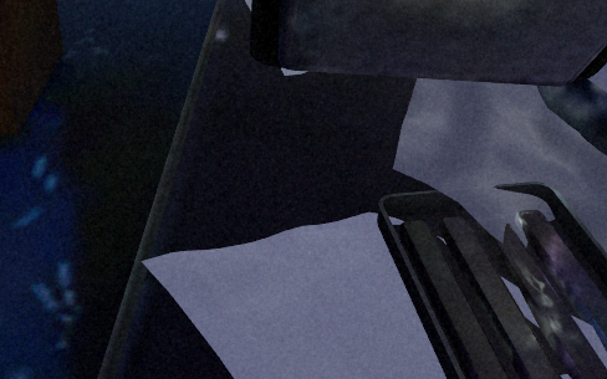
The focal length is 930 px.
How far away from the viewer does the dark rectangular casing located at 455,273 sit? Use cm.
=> 29.5
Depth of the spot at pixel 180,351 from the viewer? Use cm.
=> 26.9
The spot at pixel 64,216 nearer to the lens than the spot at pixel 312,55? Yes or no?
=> No.
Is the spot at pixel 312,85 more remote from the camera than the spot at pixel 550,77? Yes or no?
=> Yes.
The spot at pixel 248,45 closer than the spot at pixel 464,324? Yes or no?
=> No.
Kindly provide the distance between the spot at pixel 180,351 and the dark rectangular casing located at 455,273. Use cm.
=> 9.0
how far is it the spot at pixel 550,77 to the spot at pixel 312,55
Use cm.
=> 4.4
